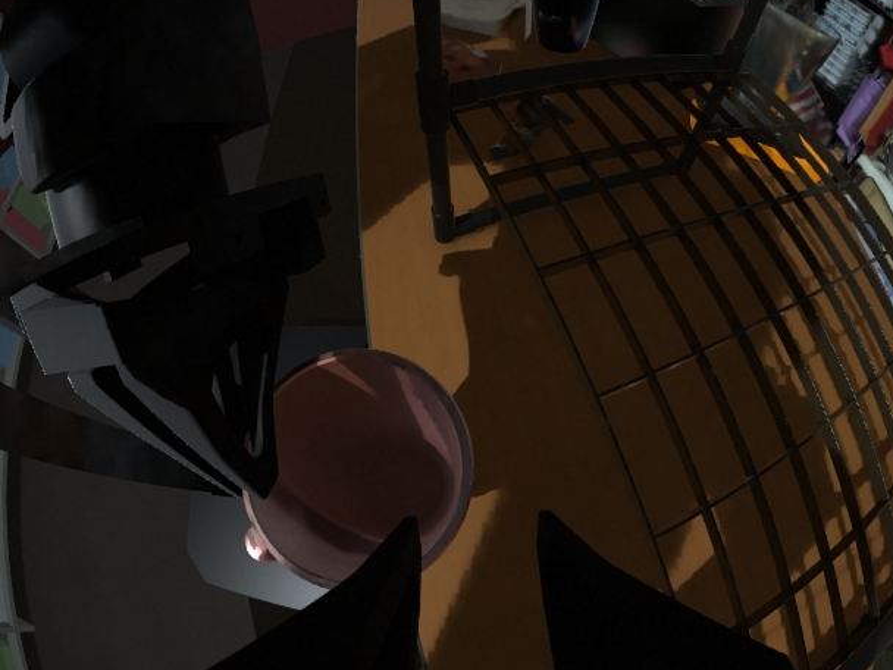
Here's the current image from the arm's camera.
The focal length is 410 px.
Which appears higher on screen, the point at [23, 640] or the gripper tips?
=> the gripper tips
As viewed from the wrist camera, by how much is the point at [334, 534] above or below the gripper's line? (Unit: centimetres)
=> down: 5.3 centimeters
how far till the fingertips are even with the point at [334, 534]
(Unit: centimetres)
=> 4.8 centimeters
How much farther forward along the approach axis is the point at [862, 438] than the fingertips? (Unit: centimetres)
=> 2.9 centimeters
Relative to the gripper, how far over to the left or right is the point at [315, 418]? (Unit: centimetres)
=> left: 7.0 centimeters
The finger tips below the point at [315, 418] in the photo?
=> yes
